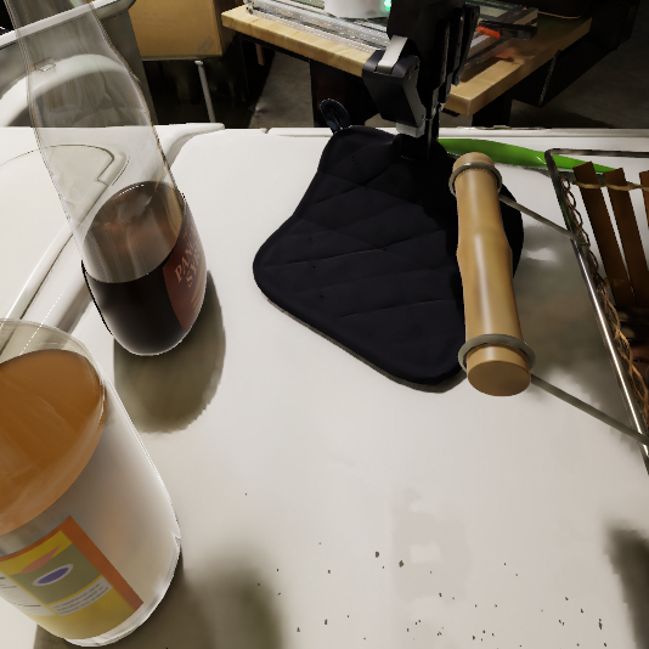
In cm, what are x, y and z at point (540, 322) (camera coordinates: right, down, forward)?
(13.4, -1.2, 34.8)

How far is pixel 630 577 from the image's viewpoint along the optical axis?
0.271 metres

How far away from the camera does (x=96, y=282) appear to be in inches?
11.42

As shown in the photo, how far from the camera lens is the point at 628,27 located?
81.2cm

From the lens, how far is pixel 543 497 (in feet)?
0.951

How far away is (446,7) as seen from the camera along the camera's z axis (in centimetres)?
27.6

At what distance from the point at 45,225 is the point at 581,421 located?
39.4 cm

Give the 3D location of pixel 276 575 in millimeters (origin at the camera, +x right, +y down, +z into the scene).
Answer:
(-23, 97, 276)

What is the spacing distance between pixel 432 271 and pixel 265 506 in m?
0.176

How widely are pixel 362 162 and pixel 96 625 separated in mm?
304

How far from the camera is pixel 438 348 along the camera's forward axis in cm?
33.1

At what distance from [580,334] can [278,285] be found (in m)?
0.192

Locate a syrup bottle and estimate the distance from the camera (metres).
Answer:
[71,119], 0.217 metres

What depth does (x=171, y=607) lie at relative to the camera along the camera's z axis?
0.889ft

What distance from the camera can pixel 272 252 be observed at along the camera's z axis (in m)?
0.385
